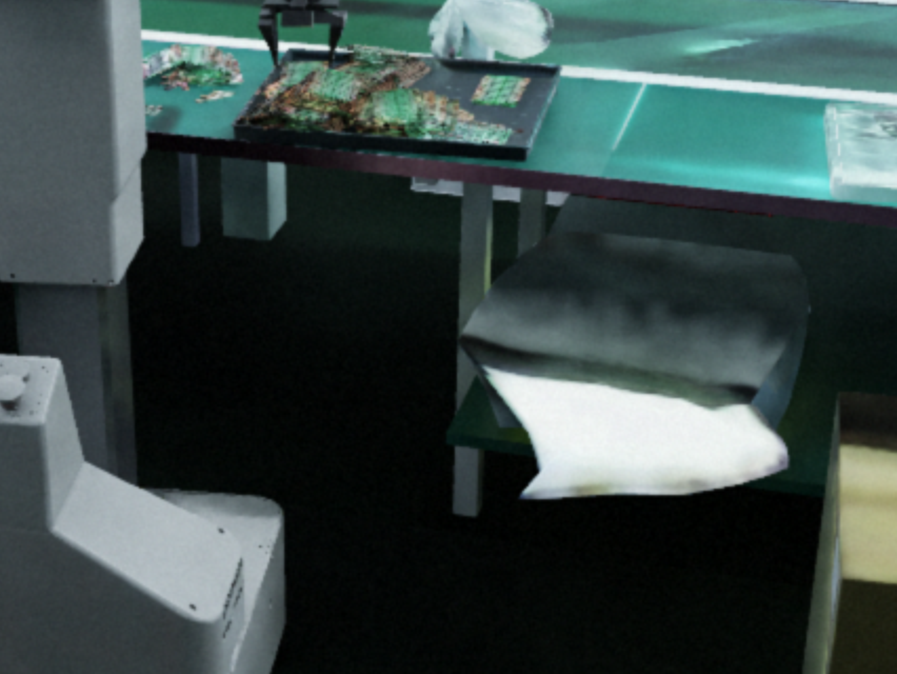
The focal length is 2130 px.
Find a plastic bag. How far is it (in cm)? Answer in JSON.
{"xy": [519, 28], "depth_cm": 303.6}
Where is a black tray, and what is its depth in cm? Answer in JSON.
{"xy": [447, 72], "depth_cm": 307.3}
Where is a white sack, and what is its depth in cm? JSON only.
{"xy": [649, 399], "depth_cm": 277.3}
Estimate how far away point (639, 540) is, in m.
3.39
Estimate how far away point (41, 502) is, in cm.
255.7
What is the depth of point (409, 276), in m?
4.28
